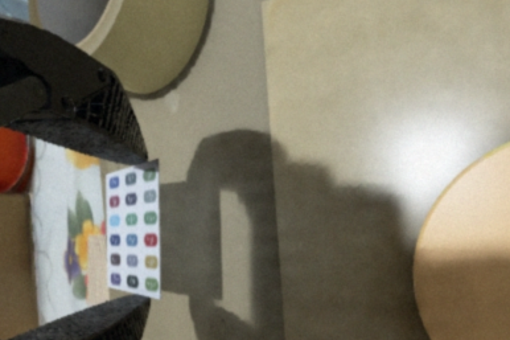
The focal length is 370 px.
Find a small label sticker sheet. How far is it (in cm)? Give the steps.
Position in the image: (130, 196)
Edges: (132, 166), (134, 293)
Span in pixels = √((134 - 132)² + (293 - 166)²) = 127 px
Real span ≈ 6.4 cm
Depth = focal length × real span / span in pixels = 370 × 6.4 / 127 = 18.6 cm
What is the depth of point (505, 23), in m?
0.132
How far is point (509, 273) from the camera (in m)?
0.117
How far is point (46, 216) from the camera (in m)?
0.304
